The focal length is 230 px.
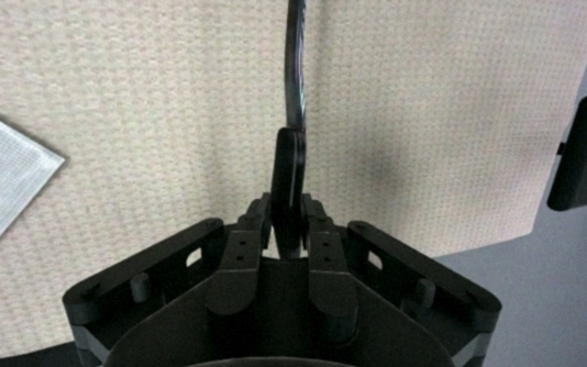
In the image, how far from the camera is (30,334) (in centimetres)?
21.7

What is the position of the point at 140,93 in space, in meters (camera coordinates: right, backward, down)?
(-0.126, -0.178, -0.074)

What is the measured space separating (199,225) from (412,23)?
0.270 metres

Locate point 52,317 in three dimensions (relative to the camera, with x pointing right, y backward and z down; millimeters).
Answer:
(-232, -218, 127)

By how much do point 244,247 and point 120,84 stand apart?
0.182 meters

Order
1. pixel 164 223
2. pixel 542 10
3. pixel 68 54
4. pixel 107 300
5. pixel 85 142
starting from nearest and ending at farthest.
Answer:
pixel 107 300, pixel 68 54, pixel 85 142, pixel 164 223, pixel 542 10

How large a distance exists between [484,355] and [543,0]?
0.394 metres

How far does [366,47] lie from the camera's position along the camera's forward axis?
8.53 inches

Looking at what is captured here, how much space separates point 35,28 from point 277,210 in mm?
212

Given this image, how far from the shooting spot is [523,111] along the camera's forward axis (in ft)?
0.992

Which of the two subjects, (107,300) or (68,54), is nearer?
(107,300)

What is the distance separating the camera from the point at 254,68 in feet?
0.641

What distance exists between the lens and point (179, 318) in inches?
2.42

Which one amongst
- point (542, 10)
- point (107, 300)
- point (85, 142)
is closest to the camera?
point (107, 300)

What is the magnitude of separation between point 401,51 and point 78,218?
13.59 inches

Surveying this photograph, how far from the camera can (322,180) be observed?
9.92 inches

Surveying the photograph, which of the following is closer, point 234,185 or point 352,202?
point 234,185

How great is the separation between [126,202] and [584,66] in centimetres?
58.3

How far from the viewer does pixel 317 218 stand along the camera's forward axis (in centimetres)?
11.5

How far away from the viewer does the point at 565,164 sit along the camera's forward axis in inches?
32.11

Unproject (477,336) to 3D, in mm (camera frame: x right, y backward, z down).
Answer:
(52, -68, 43)

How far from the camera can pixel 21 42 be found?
0.149 metres

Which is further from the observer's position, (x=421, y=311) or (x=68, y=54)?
(x=68, y=54)
